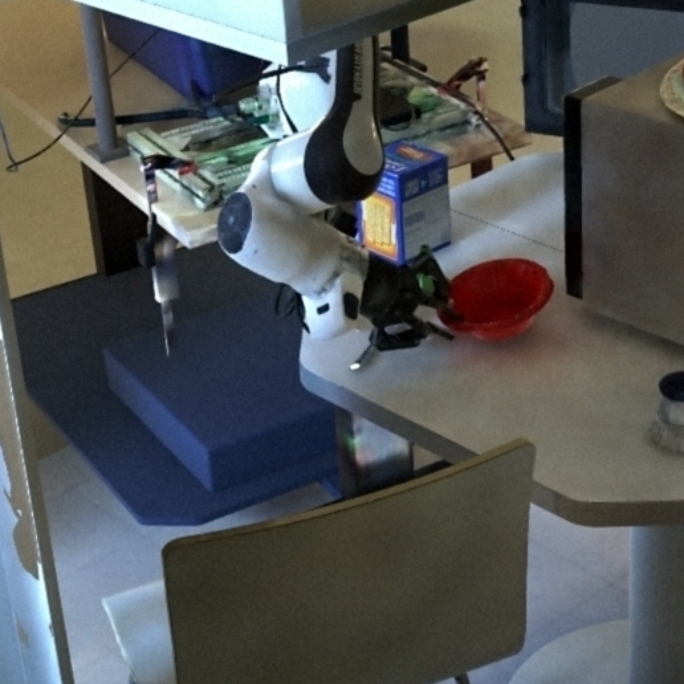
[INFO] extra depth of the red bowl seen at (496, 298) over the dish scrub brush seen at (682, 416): 0.32 m
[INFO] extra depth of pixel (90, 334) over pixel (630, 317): 1.36 m
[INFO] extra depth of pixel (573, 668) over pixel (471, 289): 0.47 m
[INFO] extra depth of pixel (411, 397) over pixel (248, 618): 0.29 m
